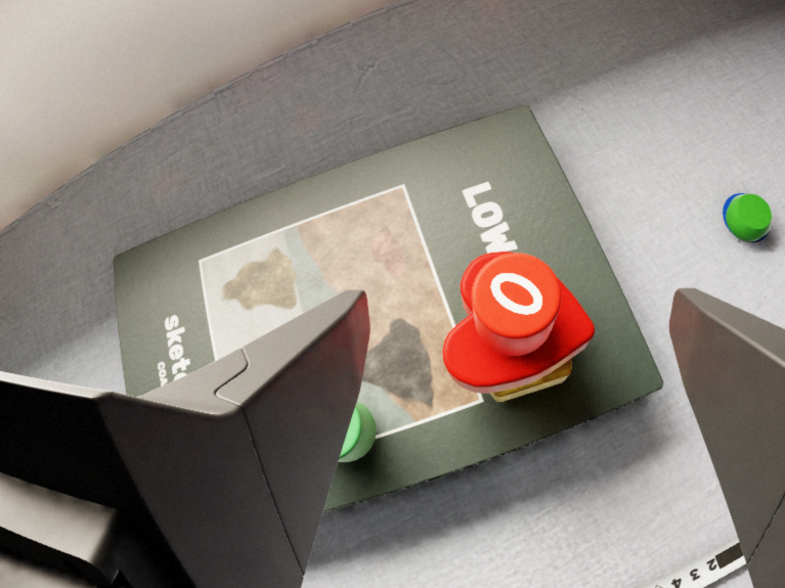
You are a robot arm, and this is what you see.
Query: Would the tool's pointing direction hit within 0.4 in of the red cylinder at pixel (504, 283)? True or false?
Result: False
Query: How long is a straight line from the fingertips to the tape measure at pixel (679, 585)? (Unit: inches)
Result: 7.9 in
Query: What lateral correction lines the TCP up with the green toy at pixel (750, 217)? (Unit: inches)
Result: Right by 5.5 in
